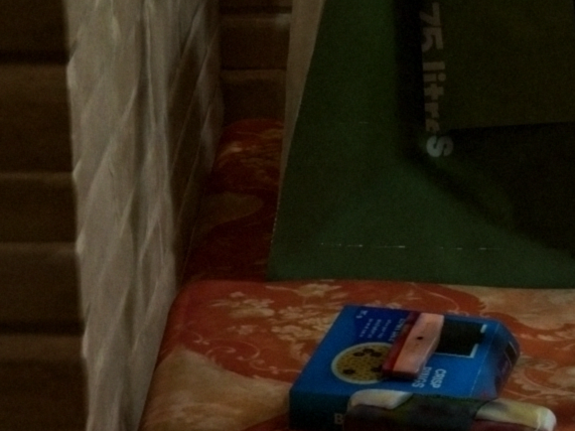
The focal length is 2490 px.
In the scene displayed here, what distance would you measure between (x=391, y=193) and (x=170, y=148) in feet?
0.658

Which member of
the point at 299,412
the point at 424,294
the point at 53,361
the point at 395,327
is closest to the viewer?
the point at 53,361

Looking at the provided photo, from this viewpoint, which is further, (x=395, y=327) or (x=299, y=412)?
(x=395, y=327)

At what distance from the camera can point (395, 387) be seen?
6.139 ft

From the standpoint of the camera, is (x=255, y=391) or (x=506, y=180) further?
(x=506, y=180)

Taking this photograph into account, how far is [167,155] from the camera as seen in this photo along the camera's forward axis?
2184 mm

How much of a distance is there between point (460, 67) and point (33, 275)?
0.661 metres

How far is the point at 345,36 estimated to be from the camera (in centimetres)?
213.8

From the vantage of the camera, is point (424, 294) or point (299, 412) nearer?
point (299, 412)

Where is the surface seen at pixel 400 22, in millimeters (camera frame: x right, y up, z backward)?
(99, 170, -2183)

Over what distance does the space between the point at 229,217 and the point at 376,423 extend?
2.122 ft

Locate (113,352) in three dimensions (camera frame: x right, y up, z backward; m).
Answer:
(-0.127, -0.100, -1.818)

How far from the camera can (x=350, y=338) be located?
197.1 centimetres

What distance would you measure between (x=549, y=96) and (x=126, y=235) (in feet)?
1.478

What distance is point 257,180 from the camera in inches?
98.30

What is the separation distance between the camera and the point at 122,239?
1.869 metres

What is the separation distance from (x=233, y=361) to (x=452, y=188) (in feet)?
1.013

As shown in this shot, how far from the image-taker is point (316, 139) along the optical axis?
2160mm

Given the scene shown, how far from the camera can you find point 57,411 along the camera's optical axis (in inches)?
65.47

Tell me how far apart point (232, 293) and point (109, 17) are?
0.426 m

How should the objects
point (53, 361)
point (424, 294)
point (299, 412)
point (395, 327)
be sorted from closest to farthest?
1. point (53, 361)
2. point (299, 412)
3. point (395, 327)
4. point (424, 294)

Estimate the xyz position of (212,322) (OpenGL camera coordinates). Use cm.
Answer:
(-6.4, -9.0, -209.2)

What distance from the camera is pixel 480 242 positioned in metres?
2.192
